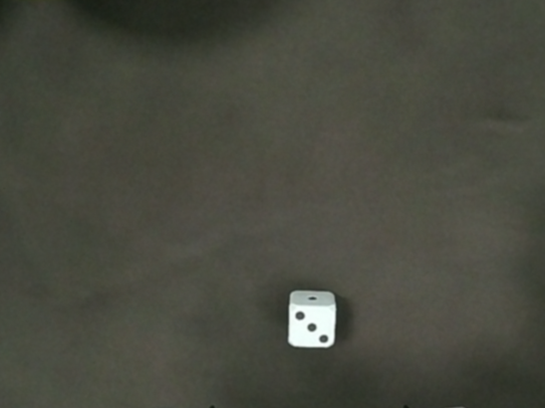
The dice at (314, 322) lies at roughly 16.3 cm from the camera.
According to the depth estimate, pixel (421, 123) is 16.5 cm from the camera.
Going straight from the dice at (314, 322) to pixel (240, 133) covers 6.9 cm.
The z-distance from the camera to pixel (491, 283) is 17.3 cm.
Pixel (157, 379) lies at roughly 19.0 cm from the camera.
